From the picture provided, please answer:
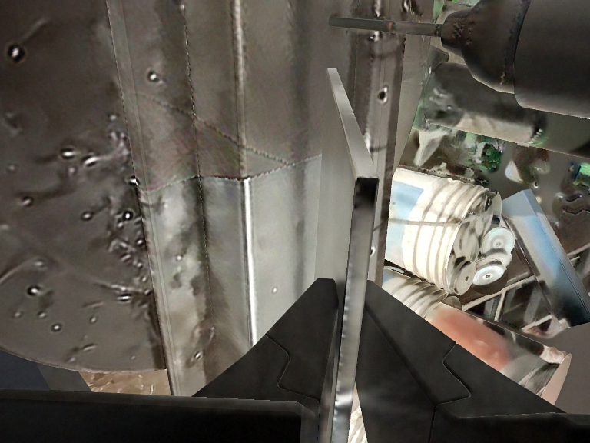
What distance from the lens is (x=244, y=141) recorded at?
201 mm

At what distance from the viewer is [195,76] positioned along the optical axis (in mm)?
209

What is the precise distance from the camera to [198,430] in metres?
0.03

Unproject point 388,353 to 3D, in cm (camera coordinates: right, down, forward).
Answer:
(1.5, 2.1, 7.4)

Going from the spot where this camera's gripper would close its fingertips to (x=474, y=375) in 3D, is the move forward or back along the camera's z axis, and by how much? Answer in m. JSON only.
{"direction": "back", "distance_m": 0.046}

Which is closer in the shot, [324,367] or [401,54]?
[324,367]

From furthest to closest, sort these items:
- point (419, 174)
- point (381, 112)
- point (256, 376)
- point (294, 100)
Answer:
1. point (419, 174)
2. point (381, 112)
3. point (294, 100)
4. point (256, 376)

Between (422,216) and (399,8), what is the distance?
1.01m

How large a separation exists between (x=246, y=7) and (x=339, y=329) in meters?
0.14

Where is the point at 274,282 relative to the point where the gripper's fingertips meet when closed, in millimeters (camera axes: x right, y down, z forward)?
(-21, 14, 139)

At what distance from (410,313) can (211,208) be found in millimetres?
165

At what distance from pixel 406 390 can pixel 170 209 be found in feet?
0.60

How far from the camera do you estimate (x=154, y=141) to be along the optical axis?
0.21 m

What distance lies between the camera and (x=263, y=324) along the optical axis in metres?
0.25

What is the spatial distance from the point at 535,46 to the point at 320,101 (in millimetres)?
111

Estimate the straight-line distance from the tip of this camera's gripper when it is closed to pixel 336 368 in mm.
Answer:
17

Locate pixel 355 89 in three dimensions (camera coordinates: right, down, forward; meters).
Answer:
(0.031, -0.068, 0.241)

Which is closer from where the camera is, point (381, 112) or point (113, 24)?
point (113, 24)

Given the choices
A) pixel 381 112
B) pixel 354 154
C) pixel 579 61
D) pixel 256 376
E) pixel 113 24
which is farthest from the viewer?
pixel 381 112

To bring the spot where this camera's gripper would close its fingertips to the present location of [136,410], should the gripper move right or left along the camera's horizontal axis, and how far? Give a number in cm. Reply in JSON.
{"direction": "left", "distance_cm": 2.2}

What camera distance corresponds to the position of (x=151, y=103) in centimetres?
20.3

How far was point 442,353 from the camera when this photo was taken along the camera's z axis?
70 mm

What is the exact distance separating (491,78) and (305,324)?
11.3 cm

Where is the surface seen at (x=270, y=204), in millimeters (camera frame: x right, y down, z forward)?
(-12, -8, 226)

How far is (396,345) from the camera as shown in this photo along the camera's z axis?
7.2 centimetres

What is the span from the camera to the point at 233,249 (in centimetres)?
23.3

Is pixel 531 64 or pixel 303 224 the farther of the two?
pixel 303 224
